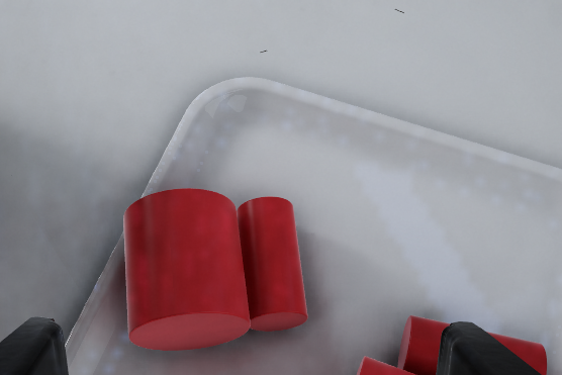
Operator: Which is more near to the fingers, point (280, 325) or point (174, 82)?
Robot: Point (280, 325).
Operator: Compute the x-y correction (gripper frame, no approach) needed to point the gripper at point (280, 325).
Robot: 1.2 cm right and 7.7 cm down.
